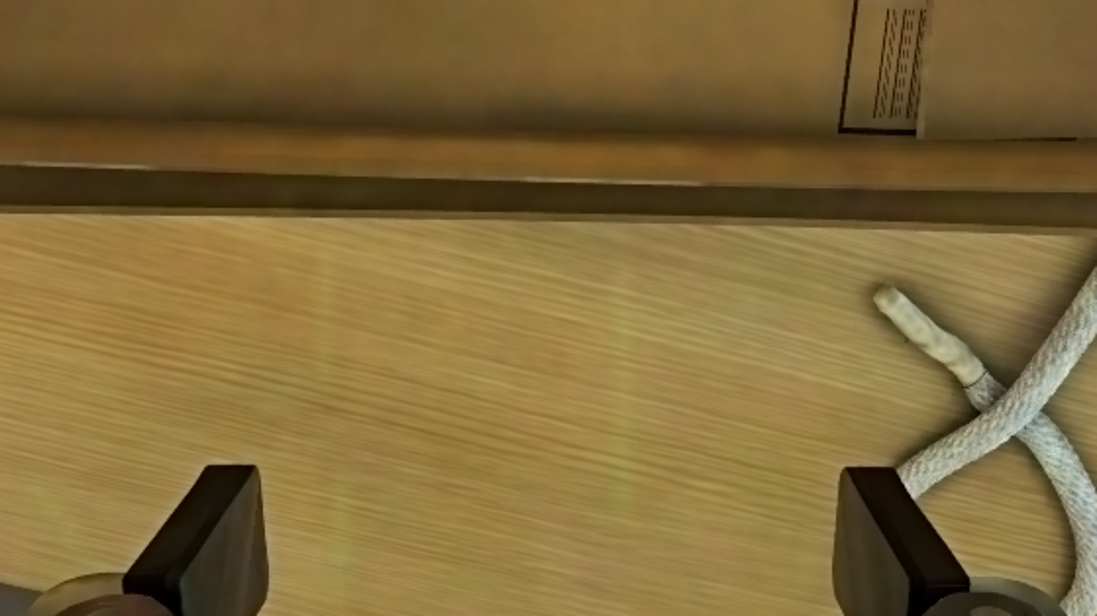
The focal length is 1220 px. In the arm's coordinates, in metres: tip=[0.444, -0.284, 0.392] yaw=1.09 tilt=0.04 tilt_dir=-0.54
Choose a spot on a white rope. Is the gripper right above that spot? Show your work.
White rope: at (929, 467)
Where the gripper would land: (566, 96)
Gap right in the image ≈ 0.172 m
Gap up in the image ≈ -0.172 m
Image right, in the arm's axes = (cos(yaw), sin(yaw)) = (cos(1.09), sin(1.09)) = (0.462, 0.887)
Image up, in the arm's axes = (-sin(yaw), cos(yaw)) = (-0.887, 0.462)
Move = gap right * image right + gap up * image up = 0.172 * (0.462, 0.887) + (-0.172) * (-0.887, 0.462) = (0.232, 0.073) m
New position = tip + move = (0.444, -0.284) + (0.232, 0.073) = (0.676, -0.211) m
Length of the move = sqrt(0.232^2 + 0.073^2) = 0.243 m
Lined up (within 0.02 m)? 0.243 >= 0.02, so no
